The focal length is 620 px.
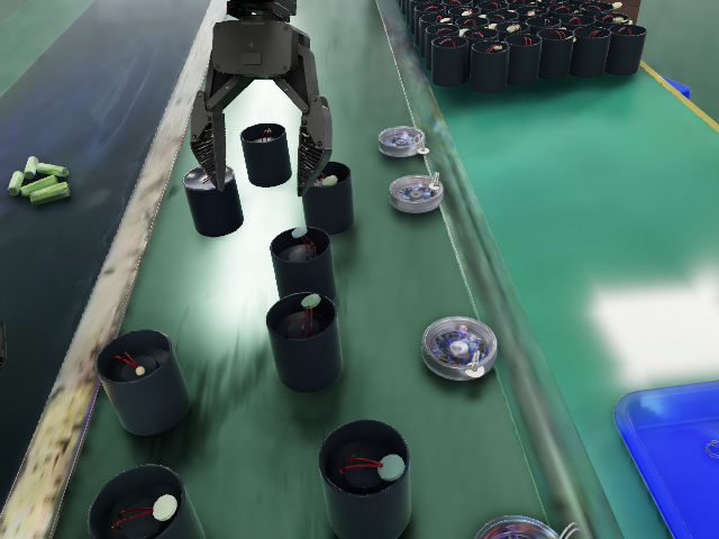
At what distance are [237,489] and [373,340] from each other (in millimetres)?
193

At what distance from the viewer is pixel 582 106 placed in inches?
38.84

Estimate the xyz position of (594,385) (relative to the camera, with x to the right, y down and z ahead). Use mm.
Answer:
(207, 102, 542)

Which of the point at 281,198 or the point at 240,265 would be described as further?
the point at 281,198

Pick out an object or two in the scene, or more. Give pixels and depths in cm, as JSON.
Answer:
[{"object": "black cylinder", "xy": [146, 387], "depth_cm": 50.0}]

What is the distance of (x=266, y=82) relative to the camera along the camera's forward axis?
1164 millimetres

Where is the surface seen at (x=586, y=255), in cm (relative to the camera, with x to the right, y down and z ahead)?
(25.3, -1.6, 68.6)

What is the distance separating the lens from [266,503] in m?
0.477

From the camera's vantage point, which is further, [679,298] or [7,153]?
[7,153]

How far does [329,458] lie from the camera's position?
0.448 metres

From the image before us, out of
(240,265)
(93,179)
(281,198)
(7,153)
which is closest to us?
(240,265)

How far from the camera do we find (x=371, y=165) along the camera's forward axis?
0.886 metres

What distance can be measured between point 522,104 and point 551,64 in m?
0.121

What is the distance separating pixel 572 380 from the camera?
54.8 cm

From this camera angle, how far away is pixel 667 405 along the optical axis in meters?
0.497

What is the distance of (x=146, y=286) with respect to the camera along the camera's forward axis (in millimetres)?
699

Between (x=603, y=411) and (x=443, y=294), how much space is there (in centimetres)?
20.2

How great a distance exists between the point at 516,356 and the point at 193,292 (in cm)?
35.3
